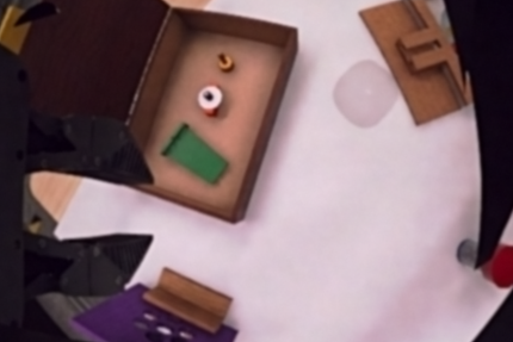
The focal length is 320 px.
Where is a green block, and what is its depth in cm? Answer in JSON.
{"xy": [178, 149], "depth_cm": 32.5}
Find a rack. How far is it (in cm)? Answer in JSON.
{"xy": [174, 291], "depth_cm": 34.6}
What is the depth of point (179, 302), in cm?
33.3
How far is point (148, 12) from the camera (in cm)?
26.6
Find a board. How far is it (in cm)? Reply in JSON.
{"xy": [102, 324], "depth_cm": 24.3}
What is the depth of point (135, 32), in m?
0.264
